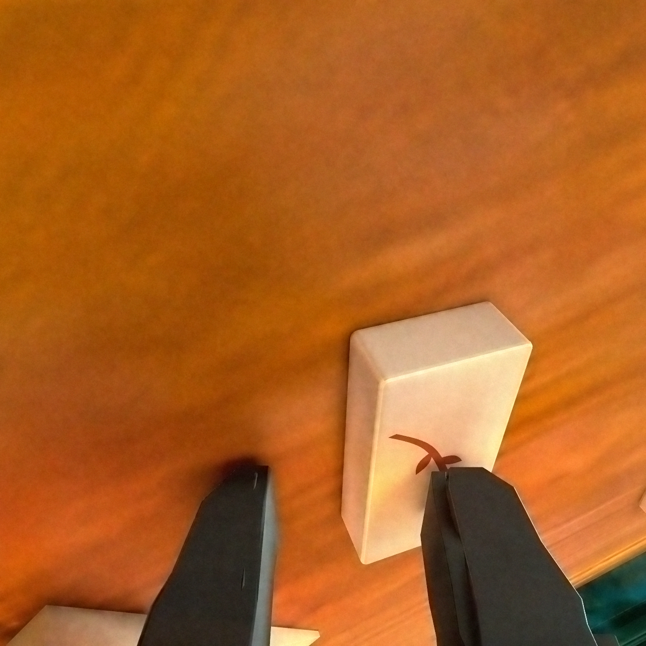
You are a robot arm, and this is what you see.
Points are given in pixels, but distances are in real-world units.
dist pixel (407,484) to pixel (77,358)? 0.07 m
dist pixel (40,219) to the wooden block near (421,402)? 0.07 m
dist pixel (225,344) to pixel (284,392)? 0.02 m
